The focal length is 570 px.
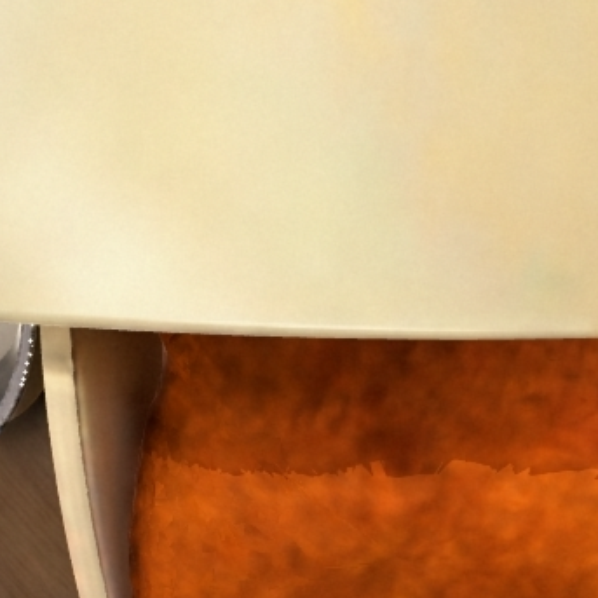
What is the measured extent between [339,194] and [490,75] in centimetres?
2.1

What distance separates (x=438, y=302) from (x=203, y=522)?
0.163 feet

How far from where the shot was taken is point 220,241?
0.201ft

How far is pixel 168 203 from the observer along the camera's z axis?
62 millimetres

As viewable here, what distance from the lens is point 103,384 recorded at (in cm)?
8.8

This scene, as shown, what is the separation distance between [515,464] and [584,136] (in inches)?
2.06

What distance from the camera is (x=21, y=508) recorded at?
0.188 metres

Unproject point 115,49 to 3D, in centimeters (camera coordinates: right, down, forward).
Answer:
(-2.3, -2.9, 6.2)

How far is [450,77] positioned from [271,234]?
0.026 meters

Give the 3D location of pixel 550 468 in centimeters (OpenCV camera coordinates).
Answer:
(3.9, 2.7, 8.1)

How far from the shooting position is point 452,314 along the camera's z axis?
2.29 inches

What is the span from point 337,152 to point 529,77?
0.023m

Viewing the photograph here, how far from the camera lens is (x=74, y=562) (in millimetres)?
82

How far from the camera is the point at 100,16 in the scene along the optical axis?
0.062m

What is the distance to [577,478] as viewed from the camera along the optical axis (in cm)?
7.9

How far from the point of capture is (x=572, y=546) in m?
0.078

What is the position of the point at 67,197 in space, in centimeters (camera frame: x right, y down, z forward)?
(-2.8, -1.1, 6.4)
